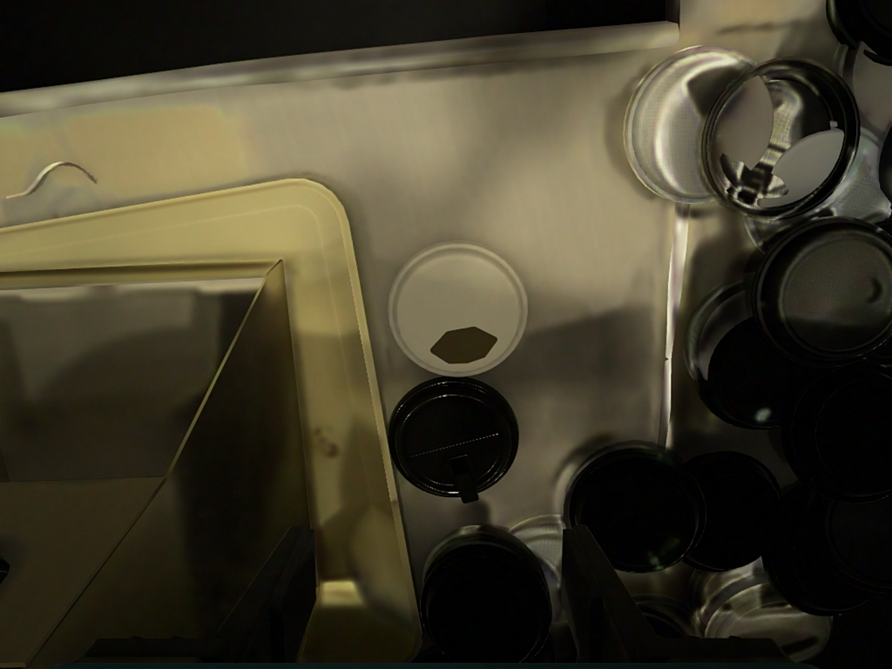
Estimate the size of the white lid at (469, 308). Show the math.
Actual size ≈ 9.0 cm
Edges: (387, 308), (527, 308)
Apparent size = 527 - 387 = 140 px
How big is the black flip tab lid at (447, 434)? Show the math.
Actual size ≈ 9.0 cm
Edges: (391, 415), (515, 457)
Apparent size = sqrt((515 - 391)^2 + (457 - 415)^2) = 131 px
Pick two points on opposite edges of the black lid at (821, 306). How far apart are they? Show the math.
Actual size ≈ 8.9 cm
Edges: (821, 217), (821, 367)
Apparent size = 367 - 217 = 150 px
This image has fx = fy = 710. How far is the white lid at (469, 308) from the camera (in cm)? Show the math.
Depth = focal length * actual size / apparent size = 710 * 9.0 / 140 = 45.6 cm
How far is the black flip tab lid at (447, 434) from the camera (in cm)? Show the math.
Depth = focal length * actual size / apparent size = 710 * 9.0 / 131 = 48.8 cm
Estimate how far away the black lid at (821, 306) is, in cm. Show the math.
Depth = focal length * actual size / apparent size = 710 * 8.9 / 150 = 42.1 cm
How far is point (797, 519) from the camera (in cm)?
47.0
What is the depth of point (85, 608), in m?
0.20
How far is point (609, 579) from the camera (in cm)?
17.4
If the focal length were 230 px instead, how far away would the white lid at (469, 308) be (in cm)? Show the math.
Depth = focal length * actual size / apparent size = 230 * 9.0 / 140 = 14.8 cm
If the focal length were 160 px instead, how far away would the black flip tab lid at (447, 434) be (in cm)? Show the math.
Depth = focal length * actual size / apparent size = 160 * 9.0 / 131 = 11.0 cm
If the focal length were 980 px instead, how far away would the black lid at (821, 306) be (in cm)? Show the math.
Depth = focal length * actual size / apparent size = 980 * 8.9 / 150 = 58.1 cm
